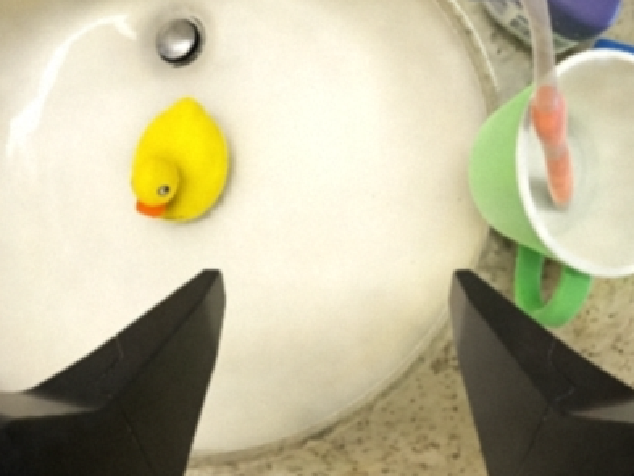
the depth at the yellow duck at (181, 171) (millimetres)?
324 millimetres
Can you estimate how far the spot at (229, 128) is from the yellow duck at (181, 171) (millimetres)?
60 millimetres
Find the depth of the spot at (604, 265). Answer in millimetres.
141 millimetres
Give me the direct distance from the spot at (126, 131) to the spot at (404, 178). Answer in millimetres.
223 millimetres
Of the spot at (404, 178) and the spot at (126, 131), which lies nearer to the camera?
the spot at (404, 178)
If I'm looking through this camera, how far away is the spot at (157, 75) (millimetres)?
369 millimetres
